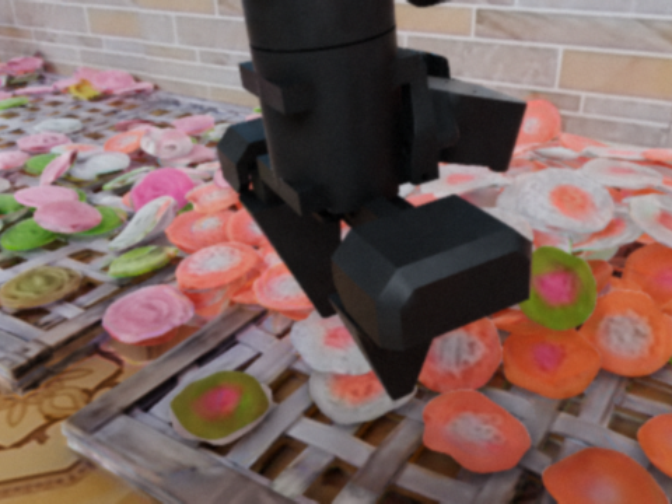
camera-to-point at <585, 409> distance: 0.43 m
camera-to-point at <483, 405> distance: 0.43 m
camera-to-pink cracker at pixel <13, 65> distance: 1.19 m
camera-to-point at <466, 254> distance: 0.22 m
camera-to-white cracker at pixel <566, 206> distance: 0.52 m
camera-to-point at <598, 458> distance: 0.39 m
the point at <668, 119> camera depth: 0.74 m
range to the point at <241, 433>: 0.41 m
